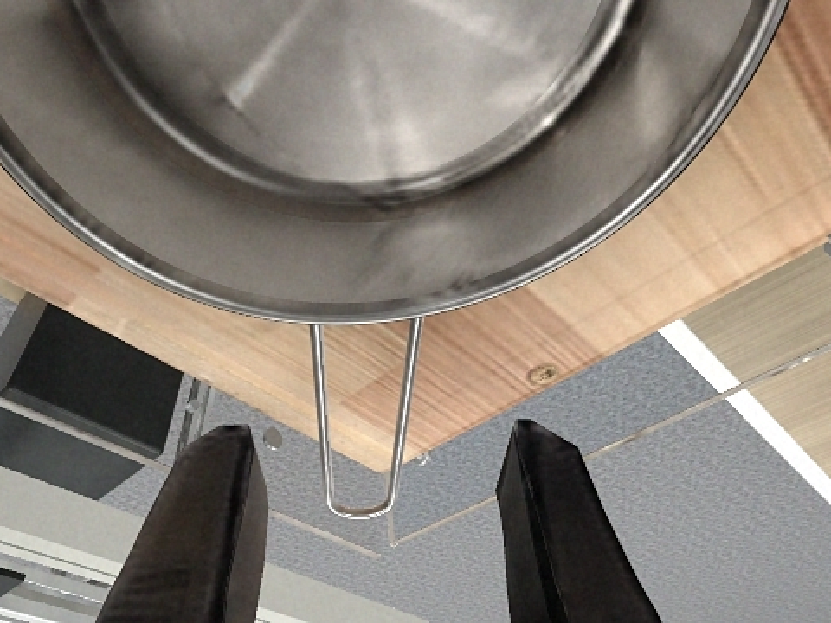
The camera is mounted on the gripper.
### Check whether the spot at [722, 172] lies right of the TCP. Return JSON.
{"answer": true}

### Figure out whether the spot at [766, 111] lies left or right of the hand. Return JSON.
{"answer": "right"}

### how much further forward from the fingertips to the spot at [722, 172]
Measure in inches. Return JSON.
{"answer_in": 1.7}

